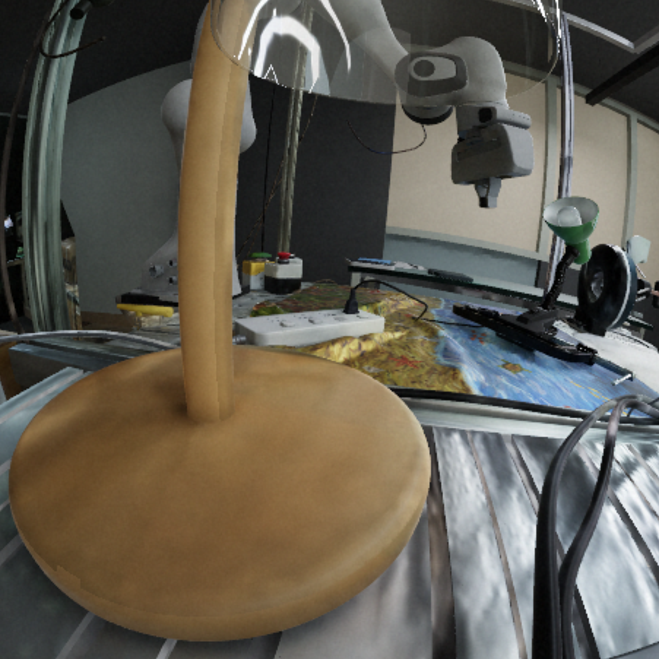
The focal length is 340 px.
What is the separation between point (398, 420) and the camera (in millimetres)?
119

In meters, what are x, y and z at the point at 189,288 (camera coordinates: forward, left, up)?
(0.095, 0.041, 0.013)

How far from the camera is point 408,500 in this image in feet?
0.261

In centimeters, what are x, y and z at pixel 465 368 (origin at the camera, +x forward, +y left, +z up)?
(39.1, -16.4, -4.5)

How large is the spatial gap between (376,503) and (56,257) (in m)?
0.334

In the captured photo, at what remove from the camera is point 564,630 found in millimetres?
33

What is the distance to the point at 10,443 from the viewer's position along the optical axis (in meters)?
0.098

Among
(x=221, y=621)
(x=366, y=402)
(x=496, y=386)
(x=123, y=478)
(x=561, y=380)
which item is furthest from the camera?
(x=561, y=380)

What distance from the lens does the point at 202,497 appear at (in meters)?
0.074

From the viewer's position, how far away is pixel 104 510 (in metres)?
0.063

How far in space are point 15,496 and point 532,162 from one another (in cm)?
55.1

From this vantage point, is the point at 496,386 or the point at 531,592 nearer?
the point at 531,592

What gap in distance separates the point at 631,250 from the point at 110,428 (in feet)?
3.509

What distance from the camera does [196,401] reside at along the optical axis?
0.346 ft

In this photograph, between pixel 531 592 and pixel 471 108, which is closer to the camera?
pixel 531 592

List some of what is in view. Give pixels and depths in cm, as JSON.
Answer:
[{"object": "wooden stand", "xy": [263, 501], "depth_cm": 7.5}, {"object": "white paper", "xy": [592, 341], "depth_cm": 65.7}, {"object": "desk lamp", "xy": [589, 211], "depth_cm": 51.1}]

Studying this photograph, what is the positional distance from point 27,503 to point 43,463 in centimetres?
1.8

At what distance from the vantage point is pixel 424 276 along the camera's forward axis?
161.3 centimetres
